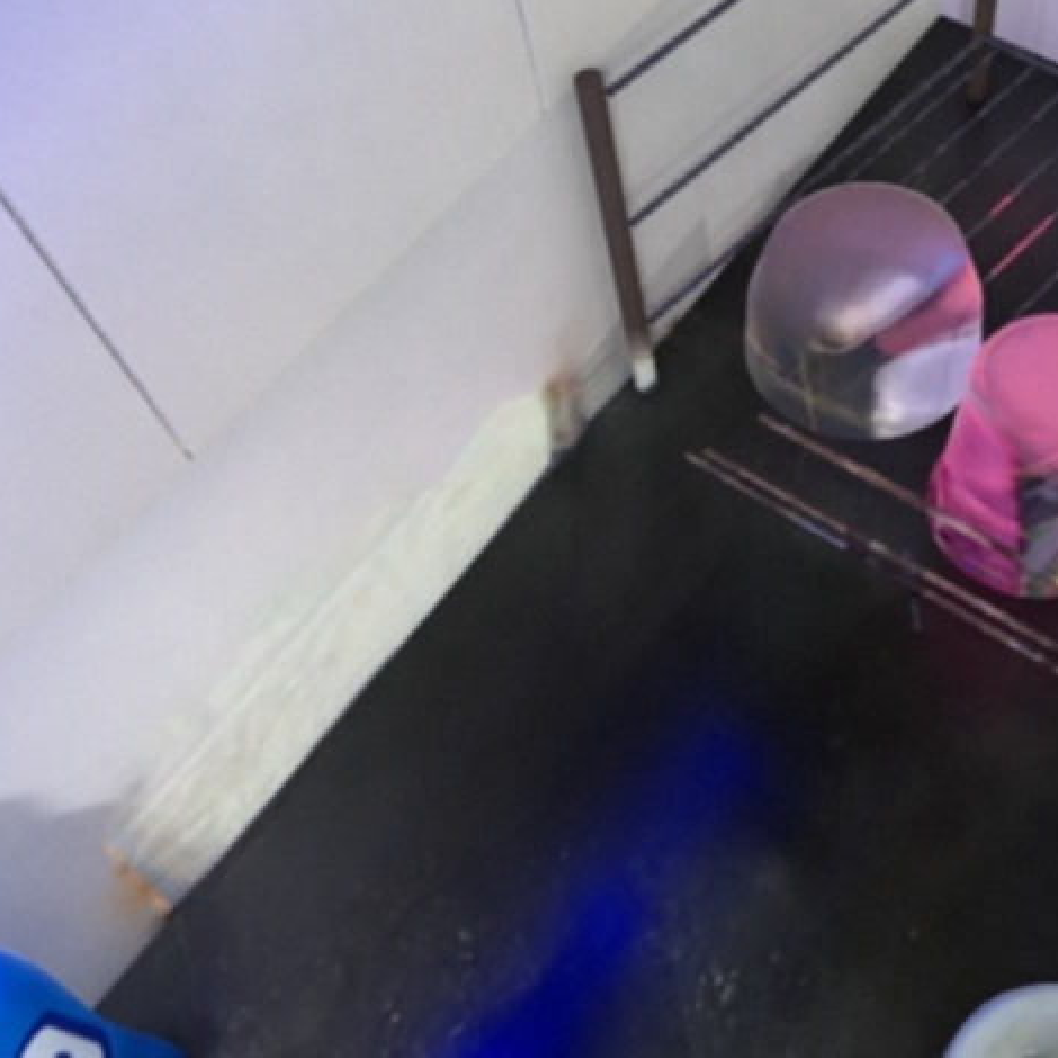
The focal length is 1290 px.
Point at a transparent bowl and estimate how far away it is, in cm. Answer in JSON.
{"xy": [829, 300], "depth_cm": 55.6}
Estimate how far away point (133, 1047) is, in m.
0.477
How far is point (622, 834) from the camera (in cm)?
55.7
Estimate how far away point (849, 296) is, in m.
0.553
